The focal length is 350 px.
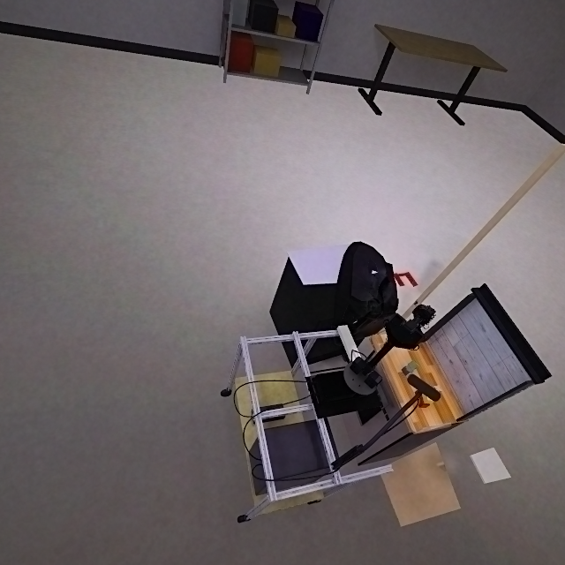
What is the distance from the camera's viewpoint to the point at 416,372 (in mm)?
1407

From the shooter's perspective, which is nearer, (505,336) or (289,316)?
(505,336)

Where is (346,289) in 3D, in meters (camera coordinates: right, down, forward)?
(0.298, 0.031, 1.632)

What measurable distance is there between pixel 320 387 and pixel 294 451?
0.227 meters

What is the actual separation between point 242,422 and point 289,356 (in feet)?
1.641

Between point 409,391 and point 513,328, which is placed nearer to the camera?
point 513,328

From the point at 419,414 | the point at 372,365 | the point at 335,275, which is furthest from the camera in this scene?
the point at 335,275

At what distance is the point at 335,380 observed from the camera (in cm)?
121.0

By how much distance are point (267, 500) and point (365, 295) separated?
35.45 inches

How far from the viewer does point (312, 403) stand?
122.9cm

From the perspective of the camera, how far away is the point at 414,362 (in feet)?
4.395

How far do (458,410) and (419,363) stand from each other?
0.217 metres

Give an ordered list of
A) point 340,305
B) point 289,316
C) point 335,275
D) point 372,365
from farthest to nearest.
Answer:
point 289,316 > point 335,275 > point 340,305 > point 372,365

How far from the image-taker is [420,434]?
133.0 cm

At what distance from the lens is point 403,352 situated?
1453mm

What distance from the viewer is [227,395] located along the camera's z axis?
5.601 feet

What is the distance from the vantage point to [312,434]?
48.19 inches

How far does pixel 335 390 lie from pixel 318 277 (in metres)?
0.627

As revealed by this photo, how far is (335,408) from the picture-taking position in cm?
121.0

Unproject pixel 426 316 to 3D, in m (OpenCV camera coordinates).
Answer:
(0.462, 0.109, 1.123)

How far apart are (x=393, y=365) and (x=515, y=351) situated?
431 millimetres

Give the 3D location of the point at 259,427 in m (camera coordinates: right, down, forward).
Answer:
(-0.072, 0.467, 1.129)
